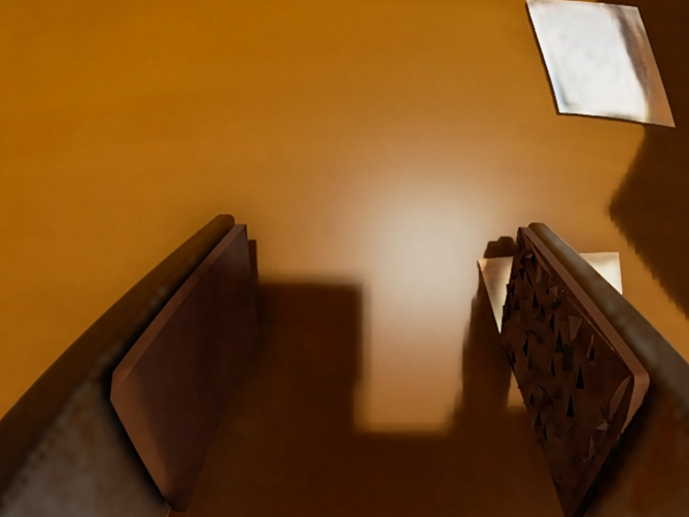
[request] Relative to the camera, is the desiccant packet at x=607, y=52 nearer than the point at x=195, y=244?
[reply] no
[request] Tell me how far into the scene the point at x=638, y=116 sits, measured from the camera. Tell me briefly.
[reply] Its depth is about 93 mm.
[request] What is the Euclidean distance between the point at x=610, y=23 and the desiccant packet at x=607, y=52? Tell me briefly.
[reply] Roughly 11 mm in a straight line.
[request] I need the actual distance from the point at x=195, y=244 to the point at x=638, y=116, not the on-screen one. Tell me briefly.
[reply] Just about 108 mm.
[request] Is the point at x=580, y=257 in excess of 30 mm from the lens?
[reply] yes
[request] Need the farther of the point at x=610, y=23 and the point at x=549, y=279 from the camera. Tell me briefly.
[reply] The point at x=610, y=23.
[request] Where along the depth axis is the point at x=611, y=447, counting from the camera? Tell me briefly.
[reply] Somewhere near 39 mm.
